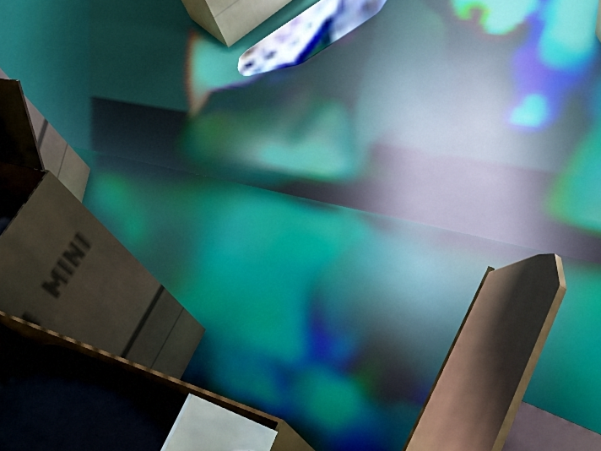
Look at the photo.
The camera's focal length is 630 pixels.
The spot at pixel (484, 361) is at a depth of 127mm.
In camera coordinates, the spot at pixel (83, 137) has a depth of 745mm.
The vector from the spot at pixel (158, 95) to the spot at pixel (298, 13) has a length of 195mm.
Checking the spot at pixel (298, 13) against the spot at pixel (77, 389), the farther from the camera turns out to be the spot at pixel (298, 13).
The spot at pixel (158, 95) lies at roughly 748mm from the camera.
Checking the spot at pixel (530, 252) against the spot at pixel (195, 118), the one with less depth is the spot at pixel (530, 252).
